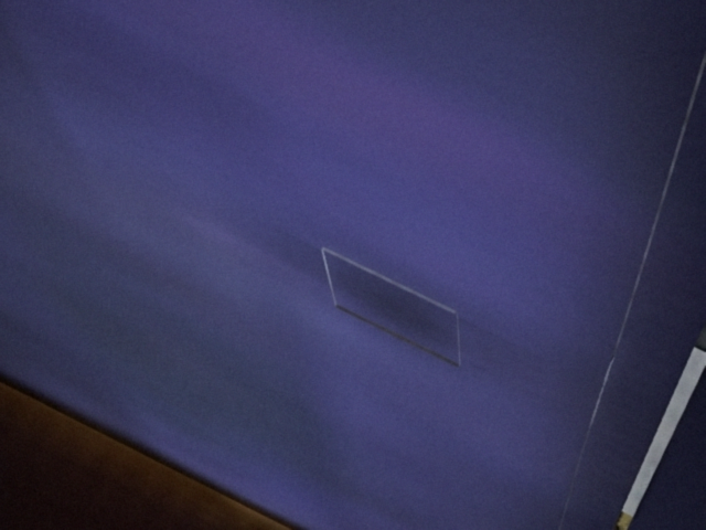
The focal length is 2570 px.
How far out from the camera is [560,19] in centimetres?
80.4

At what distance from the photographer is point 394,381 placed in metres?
1.511

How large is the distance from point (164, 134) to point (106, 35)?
0.402 feet

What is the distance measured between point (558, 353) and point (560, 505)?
1.333 feet

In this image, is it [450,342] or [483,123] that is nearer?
[483,123]

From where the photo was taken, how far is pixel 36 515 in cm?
251.0

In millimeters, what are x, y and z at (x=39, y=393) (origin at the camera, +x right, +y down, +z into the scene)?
(-302, 124, 2472)

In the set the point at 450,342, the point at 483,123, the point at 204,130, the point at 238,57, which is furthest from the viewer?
the point at 450,342

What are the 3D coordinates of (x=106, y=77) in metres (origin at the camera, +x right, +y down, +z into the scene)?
(-0.112, -0.085, 1.165)

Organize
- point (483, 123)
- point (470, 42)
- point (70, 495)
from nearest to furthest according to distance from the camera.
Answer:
point (470, 42) < point (483, 123) < point (70, 495)

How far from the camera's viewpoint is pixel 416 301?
50.51 inches

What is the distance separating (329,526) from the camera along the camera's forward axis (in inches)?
91.45

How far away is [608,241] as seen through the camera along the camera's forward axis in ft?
3.319

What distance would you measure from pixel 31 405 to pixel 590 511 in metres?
1.051

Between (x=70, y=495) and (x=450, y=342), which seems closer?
(x=450, y=342)

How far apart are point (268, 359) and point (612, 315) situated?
1.850 feet

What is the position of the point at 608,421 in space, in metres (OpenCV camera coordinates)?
(0.132, 0.080, 1.323)

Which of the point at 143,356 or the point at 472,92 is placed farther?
the point at 143,356

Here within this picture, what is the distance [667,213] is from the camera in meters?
0.939

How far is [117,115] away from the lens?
122.3 cm

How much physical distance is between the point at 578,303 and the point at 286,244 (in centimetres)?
22.6

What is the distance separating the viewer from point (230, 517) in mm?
2504

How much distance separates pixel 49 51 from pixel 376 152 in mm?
194
